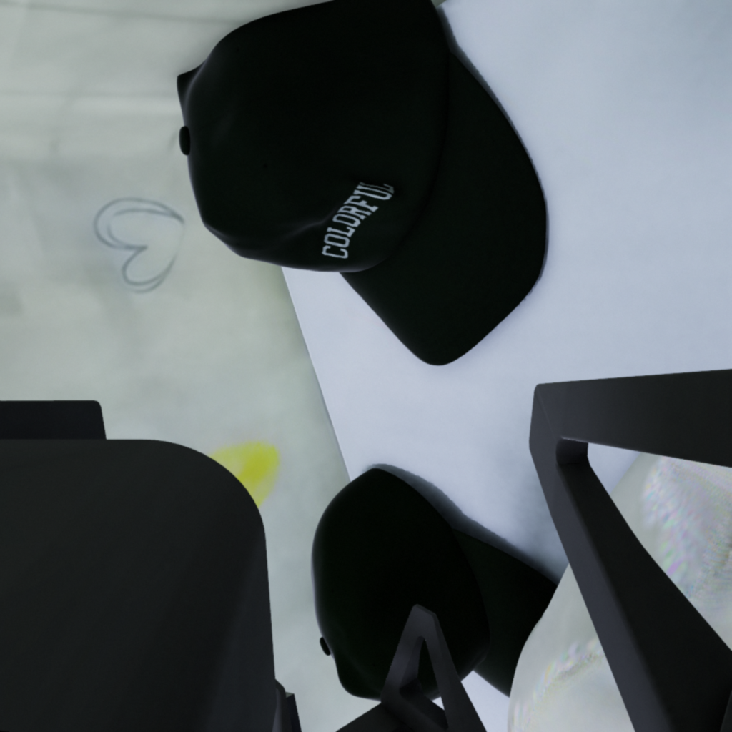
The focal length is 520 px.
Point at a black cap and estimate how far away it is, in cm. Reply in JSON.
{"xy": [427, 191], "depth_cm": 30.5}
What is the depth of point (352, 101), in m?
0.27
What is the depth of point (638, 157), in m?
0.24
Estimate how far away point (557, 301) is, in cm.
29.4
